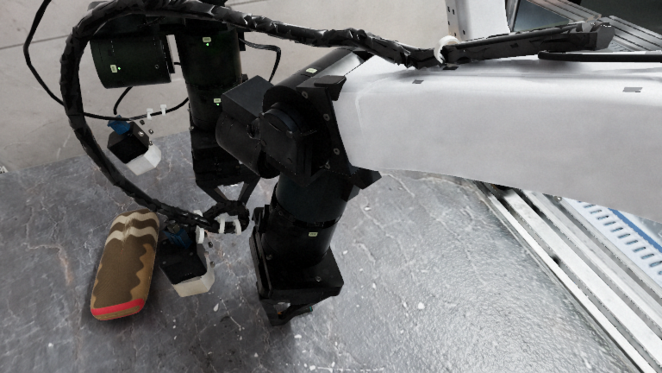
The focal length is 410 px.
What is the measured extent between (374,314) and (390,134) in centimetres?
27.8

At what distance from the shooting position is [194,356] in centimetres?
41.9

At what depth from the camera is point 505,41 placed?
0.175 m

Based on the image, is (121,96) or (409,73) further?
(121,96)

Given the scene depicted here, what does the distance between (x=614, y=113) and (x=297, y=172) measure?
0.546 ft

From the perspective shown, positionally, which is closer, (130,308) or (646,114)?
(646,114)

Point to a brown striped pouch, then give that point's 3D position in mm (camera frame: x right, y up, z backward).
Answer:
(109,300), at (-239, -123, -441)

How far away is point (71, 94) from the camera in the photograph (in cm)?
23.5

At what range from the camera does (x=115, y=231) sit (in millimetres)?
515

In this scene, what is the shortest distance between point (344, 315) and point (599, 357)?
0.808 feet

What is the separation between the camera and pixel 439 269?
47.2cm

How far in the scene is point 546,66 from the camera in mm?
168

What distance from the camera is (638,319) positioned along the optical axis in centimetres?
40.9

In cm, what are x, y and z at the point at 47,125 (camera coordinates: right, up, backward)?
(-50.0, 10.7, -72.1)

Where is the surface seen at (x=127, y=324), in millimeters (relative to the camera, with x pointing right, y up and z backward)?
(-227, -153, -454)

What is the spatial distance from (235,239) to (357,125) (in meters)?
0.358

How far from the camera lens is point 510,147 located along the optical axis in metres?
0.176

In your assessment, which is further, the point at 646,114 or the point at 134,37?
the point at 134,37
